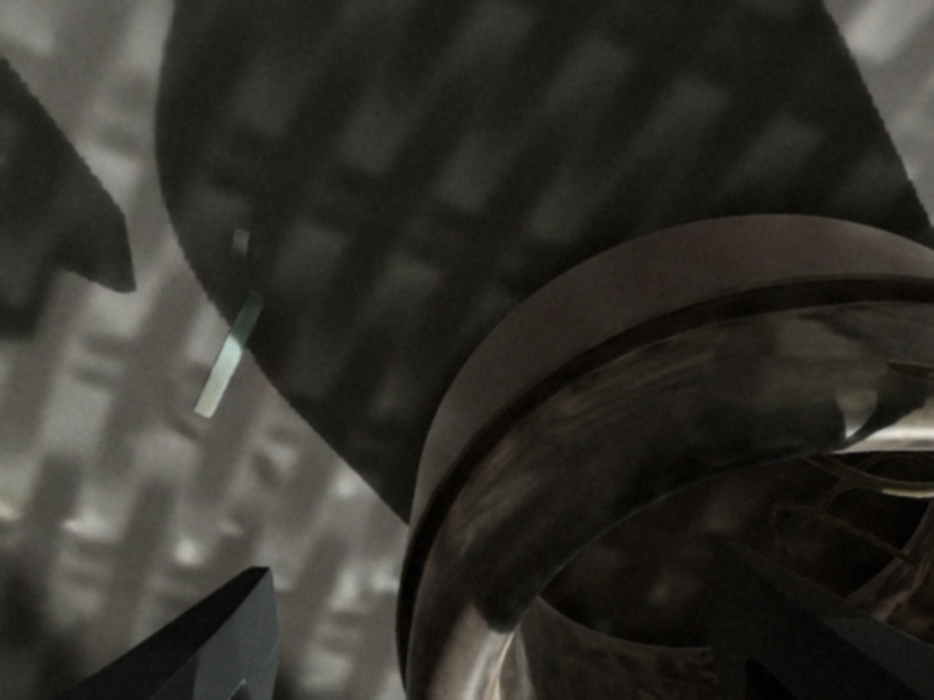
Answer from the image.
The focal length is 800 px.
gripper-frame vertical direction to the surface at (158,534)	down
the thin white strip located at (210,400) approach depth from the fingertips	37 mm
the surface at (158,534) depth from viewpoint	150 mm
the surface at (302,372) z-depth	139 mm
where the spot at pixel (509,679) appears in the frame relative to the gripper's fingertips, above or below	below
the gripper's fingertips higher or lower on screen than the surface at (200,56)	lower
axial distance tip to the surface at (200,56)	38 mm
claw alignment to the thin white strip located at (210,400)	48 mm left; 11 mm up
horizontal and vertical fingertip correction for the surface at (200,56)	42 mm left; 66 mm up
